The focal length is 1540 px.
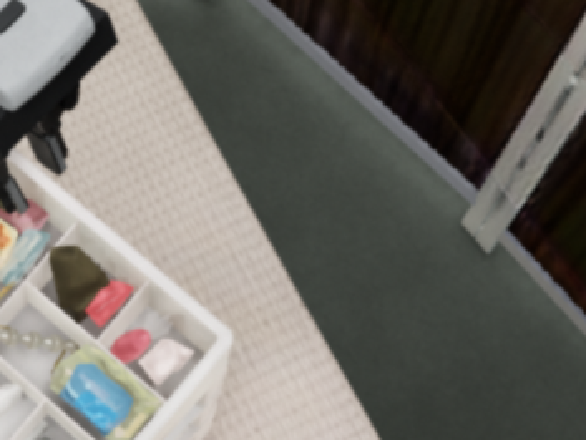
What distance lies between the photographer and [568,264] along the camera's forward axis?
6.020ft

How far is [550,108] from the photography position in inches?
62.65

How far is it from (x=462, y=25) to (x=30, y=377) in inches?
32.62

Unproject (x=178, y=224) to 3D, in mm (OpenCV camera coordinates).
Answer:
(-89, 4, 1196)

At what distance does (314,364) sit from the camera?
1.170m

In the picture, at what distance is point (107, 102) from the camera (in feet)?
4.024

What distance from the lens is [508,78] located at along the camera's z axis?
1641 mm

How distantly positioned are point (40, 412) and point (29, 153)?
333 mm

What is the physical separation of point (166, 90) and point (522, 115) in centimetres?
56.0

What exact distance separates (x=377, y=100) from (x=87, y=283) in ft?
3.454

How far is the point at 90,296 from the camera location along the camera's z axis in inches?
37.17

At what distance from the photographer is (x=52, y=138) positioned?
0.924m

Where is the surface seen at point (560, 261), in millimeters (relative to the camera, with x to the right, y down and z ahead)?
(317, 49, 1853)

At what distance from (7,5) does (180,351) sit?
260mm

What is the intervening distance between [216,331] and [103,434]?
0.092 metres

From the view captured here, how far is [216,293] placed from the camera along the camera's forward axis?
1.180m

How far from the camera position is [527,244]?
1.900 metres

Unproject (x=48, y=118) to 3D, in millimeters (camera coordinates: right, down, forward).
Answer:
(-145, -60, 909)
